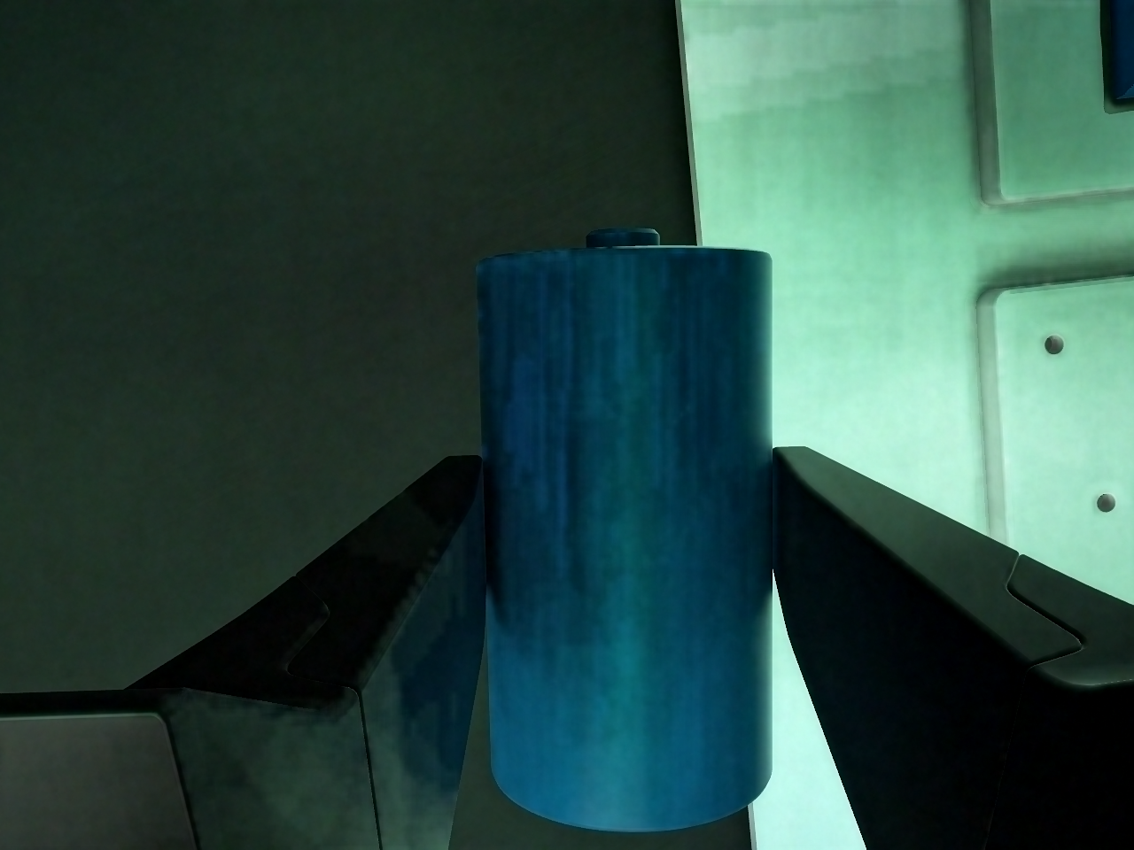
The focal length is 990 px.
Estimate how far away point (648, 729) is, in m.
0.098
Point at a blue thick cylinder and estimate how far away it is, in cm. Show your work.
Location: (593, 546)
Edges: (624, 228), (624, 832)
Apparent size = 832 - 228 = 604 px
Real size ~ 6.0 cm
Depth = focal length * real size / apparent size = 990 * 6.0 / 604 = 9.8 cm
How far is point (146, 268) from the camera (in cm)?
18.2
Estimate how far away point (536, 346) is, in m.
0.097
